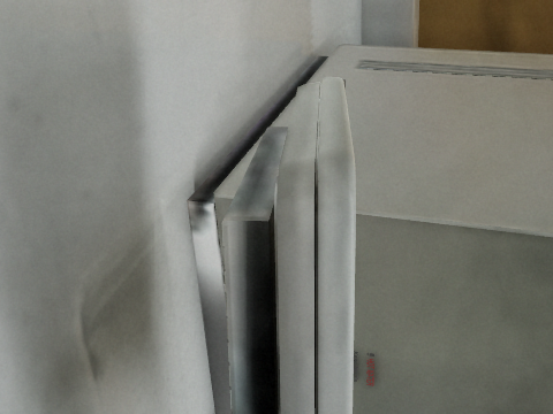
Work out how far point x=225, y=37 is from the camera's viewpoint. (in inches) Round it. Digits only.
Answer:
15
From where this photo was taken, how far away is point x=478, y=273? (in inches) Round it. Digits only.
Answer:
13
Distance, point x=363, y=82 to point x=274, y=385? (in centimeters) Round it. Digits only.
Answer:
35
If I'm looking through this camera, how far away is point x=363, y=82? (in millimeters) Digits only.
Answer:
471
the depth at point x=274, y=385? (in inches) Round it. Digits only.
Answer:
6
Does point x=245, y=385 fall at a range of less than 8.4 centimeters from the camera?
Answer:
No.
